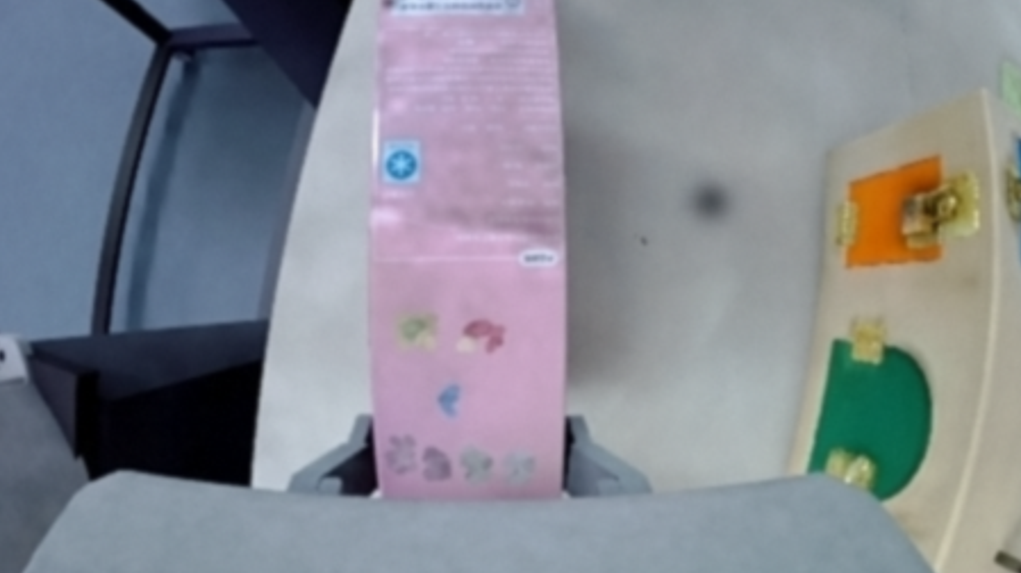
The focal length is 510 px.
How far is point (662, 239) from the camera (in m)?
0.261
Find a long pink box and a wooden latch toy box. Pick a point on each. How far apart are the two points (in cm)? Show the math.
Long pink box: at (469, 76), depth ≈ 12.6 cm
Wooden latch toy box: at (974, 198), depth ≈ 14.0 cm
Difference in the image plane ≈ 21.5 cm
Depth difference = 14.0 - 12.6 = 1.4 cm
Straight-line distance = sqrt(difference in the image plane^2 + depth difference^2) = sqrt(21.5^2 + 1.4^2) = 21.5 cm
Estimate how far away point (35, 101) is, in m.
1.013
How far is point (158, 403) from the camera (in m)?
0.283
